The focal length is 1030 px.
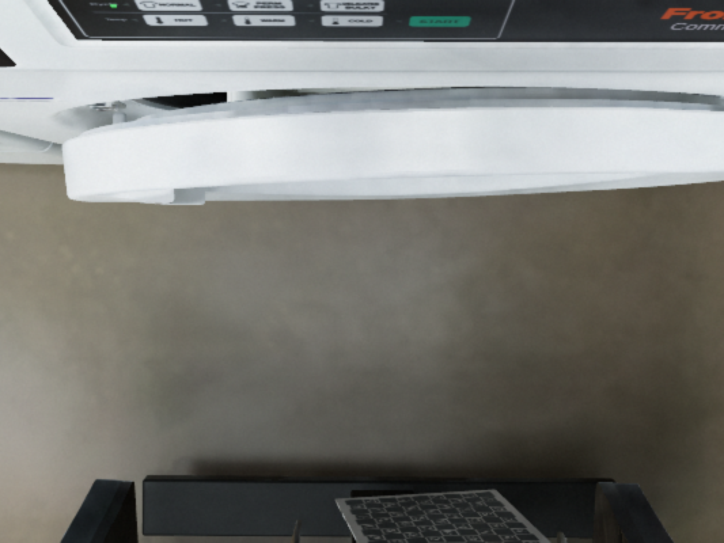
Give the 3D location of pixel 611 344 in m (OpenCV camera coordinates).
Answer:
(0.335, 0.098, 1.375)

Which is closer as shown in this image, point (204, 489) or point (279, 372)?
point (204, 489)

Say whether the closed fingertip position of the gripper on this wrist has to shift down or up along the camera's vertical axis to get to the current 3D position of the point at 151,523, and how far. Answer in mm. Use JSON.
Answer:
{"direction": "down", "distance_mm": 269}

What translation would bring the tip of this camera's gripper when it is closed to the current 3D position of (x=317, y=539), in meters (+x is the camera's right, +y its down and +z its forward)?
(-0.062, 0.315, 1.179)

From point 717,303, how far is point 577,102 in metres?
0.908

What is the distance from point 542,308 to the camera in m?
1.371

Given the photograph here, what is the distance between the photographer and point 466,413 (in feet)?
4.519

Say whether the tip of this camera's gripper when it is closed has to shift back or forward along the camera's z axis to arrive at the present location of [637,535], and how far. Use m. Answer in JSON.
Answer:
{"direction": "back", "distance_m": 0.037}

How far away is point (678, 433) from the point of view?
1383mm

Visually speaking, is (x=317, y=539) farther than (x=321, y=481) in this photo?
Yes

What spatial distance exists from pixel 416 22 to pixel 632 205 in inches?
40.25

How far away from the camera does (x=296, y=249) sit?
1.362m

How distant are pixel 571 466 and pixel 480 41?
1.052m

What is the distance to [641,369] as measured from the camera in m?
1.378

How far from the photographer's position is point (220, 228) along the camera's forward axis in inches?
53.53

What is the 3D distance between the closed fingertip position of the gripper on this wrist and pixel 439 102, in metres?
0.369

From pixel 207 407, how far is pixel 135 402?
0.095 m

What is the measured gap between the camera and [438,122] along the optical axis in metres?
0.539

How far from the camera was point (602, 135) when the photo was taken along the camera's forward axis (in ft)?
1.805

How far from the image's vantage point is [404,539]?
1.049 meters

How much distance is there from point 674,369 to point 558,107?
36.28 inches

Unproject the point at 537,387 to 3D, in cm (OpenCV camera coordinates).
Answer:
(23.5, 15.6, 137.7)

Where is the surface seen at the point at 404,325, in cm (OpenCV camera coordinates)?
(5.6, 7.1, 137.0)

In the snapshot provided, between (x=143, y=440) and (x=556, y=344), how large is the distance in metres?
0.565

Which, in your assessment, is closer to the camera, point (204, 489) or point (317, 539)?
point (204, 489)
